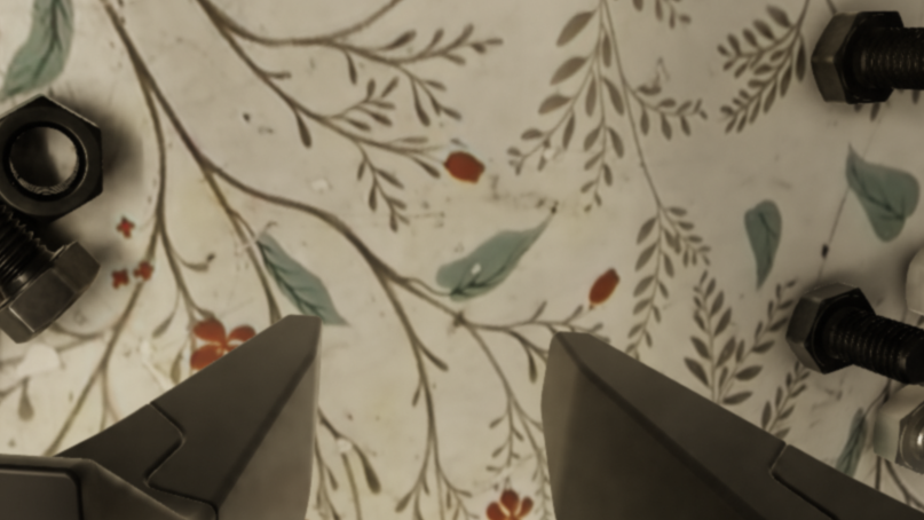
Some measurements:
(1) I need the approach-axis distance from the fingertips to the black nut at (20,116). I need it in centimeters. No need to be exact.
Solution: Around 7 centimetres to go.
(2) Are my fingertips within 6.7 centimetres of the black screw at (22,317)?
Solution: no
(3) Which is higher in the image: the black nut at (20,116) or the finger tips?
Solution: In the image, the black nut at (20,116) appears higher than the finger tips.
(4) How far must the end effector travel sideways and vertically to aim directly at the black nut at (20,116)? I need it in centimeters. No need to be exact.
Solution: Needs 7 centimetres to the left and 1 centimetre up to point at the black nut at (20,116).
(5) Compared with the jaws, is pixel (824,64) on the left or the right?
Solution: Looks like right.
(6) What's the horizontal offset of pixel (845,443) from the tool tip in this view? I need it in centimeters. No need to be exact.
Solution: 13 centimetres to the right, roughly.
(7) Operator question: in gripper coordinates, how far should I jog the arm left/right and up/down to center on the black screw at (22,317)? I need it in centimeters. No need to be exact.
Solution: To center the black screw at (22,317) on the tool axis, the gripper moves 7 centimetres to the left and 2 centimetres down.
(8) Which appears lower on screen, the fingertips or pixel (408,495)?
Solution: In the 2D image, pixel (408,495) appears lower than the fingertips.
